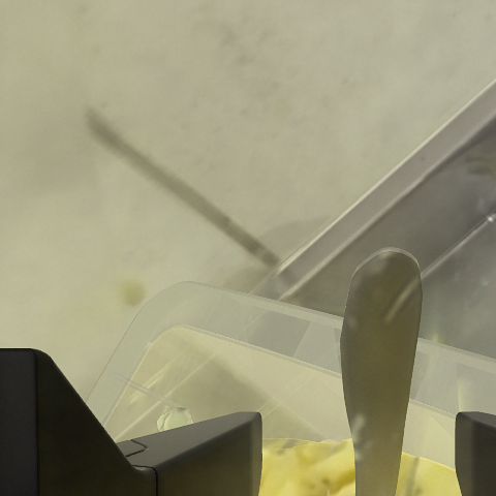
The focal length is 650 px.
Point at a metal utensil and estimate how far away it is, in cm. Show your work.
Pixel: (378, 440)
Edges: (341, 366), (412, 376)
Size in pixels = sqrt((412 - 341)**2 + (376 - 366)**2) = 72 px
True size ~ 1.7 cm
Depth = focal length * true size / size in pixels = 650 * 1.7 / 72 = 15.3 cm
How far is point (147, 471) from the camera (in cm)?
6.1
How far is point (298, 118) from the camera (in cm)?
33.1
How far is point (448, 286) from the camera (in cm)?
38.5
